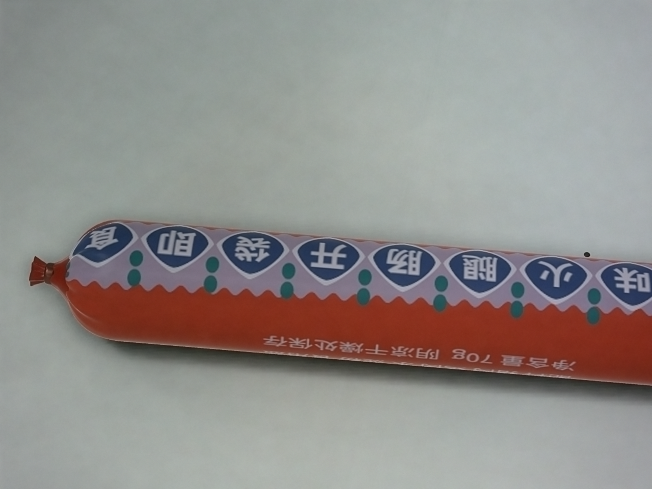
Estimate the distance between the camera and the red wrapped sausage stick at pixel (337,285).
14.8 inches

Estimate the distance between the camera and the spot at (344,58).
17.9 inches

Estimate the distance between the camera and the spot at (154,23).
18.0 inches

Estimate the distance between the camera and the spot at (104,121).
17.2 inches

Estimate the distance between the camera and the spot at (214,65).
17.7 inches

